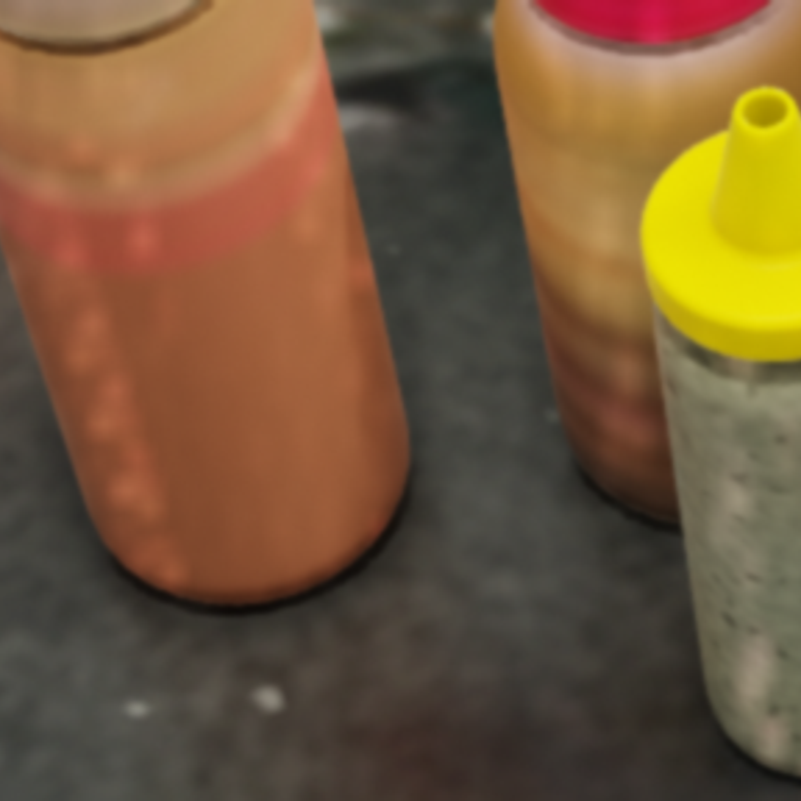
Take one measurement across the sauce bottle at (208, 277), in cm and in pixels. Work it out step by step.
Real size: about 6.7 cm
Opposite edges: (25, 319), (366, 242)
Size in the image = sqrt((366 - 25)^2 + (319 - 242)^2) = 350 px
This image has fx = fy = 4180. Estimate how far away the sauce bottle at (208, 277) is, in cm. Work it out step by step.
Distance from the camera = focal length * real size / size in the image = 4180 * 6.7 / 350 = 80.0 cm
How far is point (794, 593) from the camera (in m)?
0.761
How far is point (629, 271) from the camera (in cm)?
78.8
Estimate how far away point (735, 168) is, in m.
0.698
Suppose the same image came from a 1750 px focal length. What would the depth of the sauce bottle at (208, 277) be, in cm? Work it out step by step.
Distance from the camera = focal length * real size / size in the image = 1750 * 6.7 / 350 = 33.5 cm
